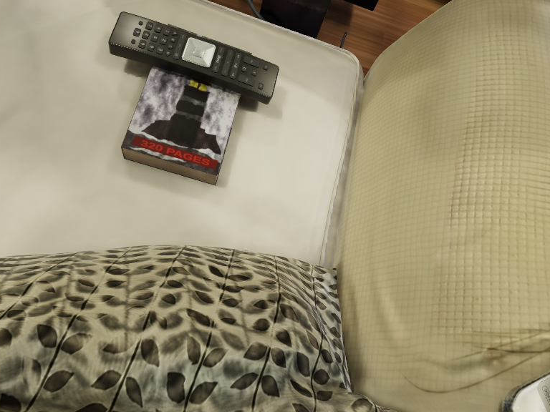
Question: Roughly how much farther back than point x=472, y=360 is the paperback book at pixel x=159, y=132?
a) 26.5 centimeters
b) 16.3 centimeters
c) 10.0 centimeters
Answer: b

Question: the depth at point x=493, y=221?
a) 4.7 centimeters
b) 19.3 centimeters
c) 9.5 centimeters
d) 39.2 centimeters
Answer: d

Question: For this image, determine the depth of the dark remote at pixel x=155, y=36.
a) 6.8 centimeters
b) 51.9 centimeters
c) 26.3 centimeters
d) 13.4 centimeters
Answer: b

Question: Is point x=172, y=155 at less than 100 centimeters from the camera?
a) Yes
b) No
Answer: a

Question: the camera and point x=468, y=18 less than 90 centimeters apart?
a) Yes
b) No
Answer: a

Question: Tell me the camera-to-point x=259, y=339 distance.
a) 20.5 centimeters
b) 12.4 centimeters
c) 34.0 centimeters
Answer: c

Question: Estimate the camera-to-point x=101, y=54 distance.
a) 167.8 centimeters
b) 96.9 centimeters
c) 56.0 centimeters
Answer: c

